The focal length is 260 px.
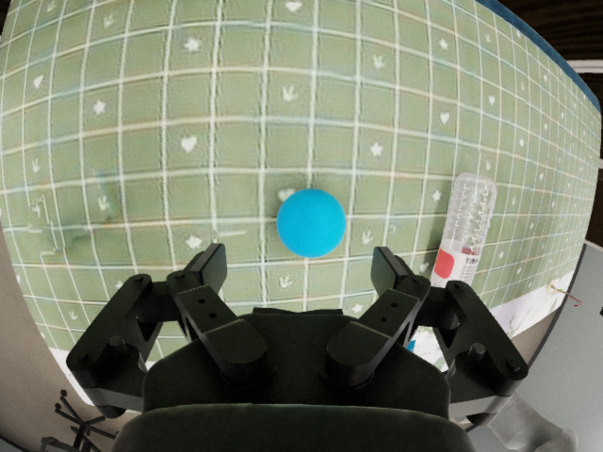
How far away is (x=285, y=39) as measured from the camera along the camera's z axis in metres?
0.205

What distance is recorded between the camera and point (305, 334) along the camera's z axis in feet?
0.239

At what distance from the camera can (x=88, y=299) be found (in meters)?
0.240

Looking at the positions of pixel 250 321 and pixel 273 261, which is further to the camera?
pixel 273 261

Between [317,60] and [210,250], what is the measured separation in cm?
20.6

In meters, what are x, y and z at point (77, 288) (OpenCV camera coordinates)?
(-0.279, 0.078, 0.233)

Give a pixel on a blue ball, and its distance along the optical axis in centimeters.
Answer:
(315,215), 20.6 centimeters

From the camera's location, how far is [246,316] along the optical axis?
80 mm

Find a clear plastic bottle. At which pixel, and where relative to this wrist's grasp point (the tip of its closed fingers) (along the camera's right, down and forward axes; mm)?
(453, 254), offset (185, 17, 124)

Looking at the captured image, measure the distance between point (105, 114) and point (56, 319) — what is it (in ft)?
0.967

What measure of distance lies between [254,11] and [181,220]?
0.222m

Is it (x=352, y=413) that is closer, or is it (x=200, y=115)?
(x=352, y=413)

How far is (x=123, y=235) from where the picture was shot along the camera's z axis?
230mm

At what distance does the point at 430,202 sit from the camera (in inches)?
11.61

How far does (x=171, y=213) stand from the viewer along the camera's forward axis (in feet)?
0.774

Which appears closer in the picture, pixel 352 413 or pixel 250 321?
pixel 352 413

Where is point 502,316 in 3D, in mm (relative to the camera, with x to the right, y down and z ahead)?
(456, 206, 440)

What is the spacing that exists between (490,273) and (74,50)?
674 millimetres

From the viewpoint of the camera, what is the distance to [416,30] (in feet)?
0.730
